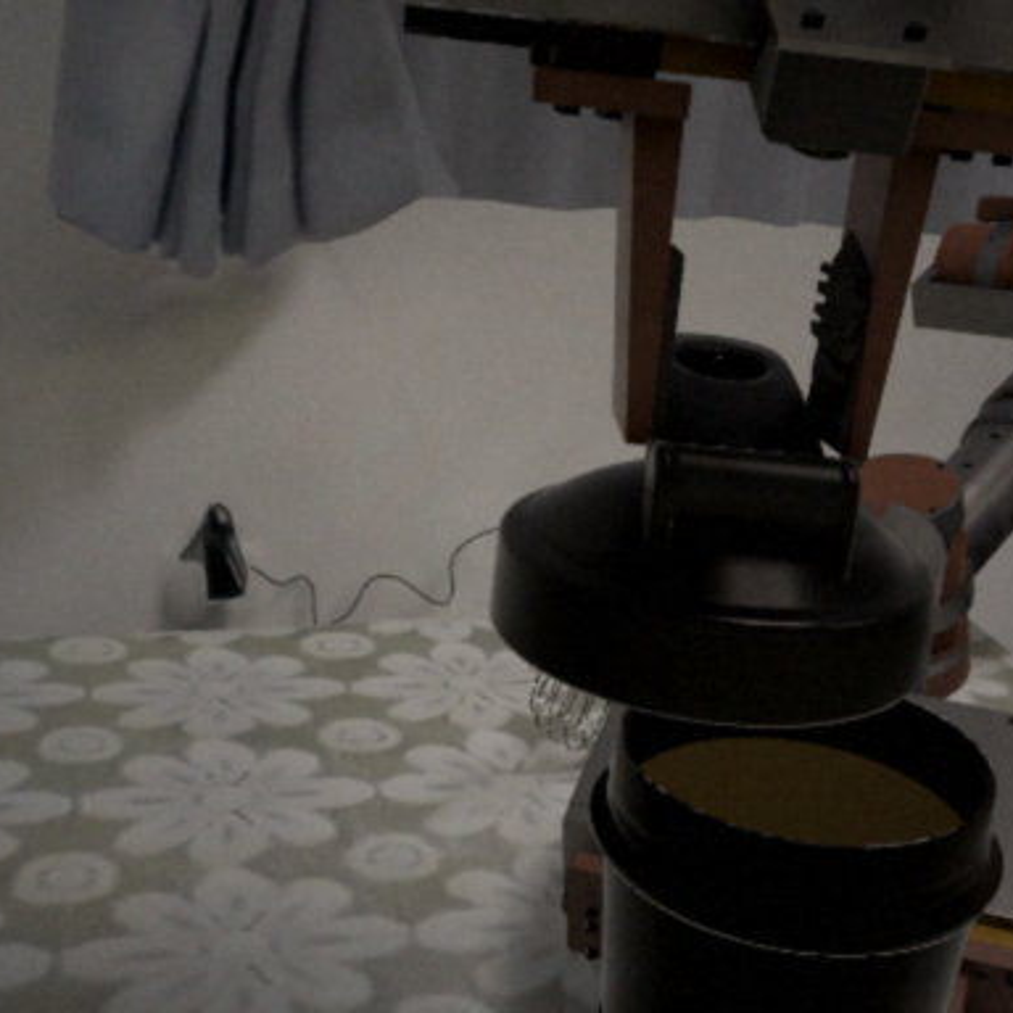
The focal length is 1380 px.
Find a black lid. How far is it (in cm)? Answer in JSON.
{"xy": [695, 573], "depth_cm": 24.9}
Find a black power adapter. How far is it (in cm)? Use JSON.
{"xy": [217, 550], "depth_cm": 119.2}
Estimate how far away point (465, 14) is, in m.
0.253
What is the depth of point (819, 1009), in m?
0.267
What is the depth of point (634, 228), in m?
0.249
